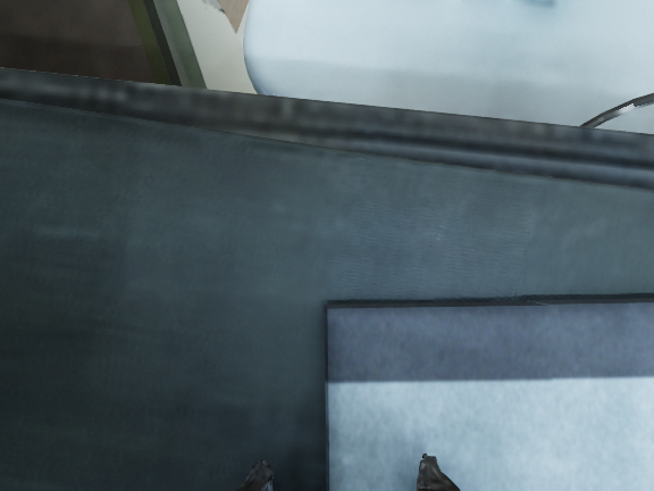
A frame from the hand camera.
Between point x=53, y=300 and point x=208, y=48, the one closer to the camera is point x=53, y=300.
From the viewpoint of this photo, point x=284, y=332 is 5 inches away.
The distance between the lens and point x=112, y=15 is 12 inches.
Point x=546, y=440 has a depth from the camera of 5 inches.
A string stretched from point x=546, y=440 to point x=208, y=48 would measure 18 inches.
